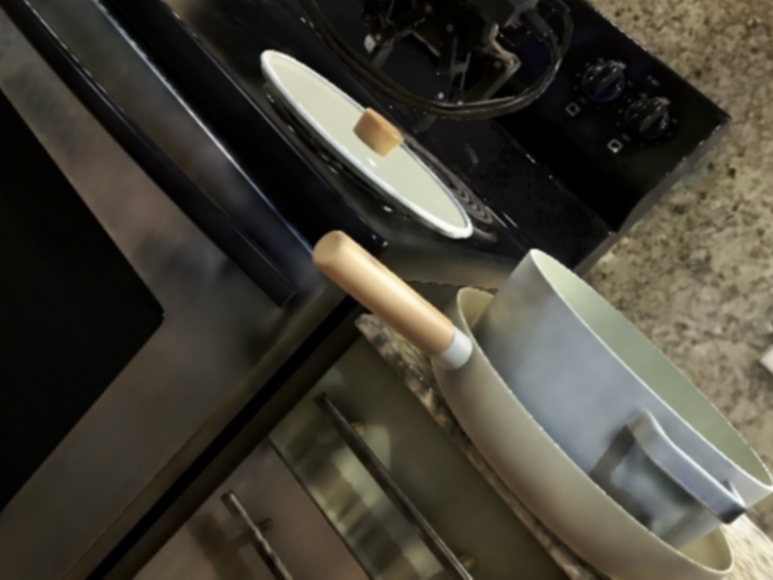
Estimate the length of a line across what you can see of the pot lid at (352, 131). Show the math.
Real span ~ 24.5 cm
Edges: (264, 52), (469, 235)
Apparent span = sqrt((469 - 264)**2 + (235 - 52)**2) = 275 px
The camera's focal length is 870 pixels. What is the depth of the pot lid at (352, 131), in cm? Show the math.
Distance from the camera = focal length * real span / apparent span = 870 * 24.5 / 275 = 77.5 cm
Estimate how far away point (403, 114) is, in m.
1.23
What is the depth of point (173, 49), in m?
0.71
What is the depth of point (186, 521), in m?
0.80
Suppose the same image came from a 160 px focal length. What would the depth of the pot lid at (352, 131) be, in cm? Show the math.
Distance from the camera = focal length * real span / apparent span = 160 * 24.5 / 275 = 14.3 cm
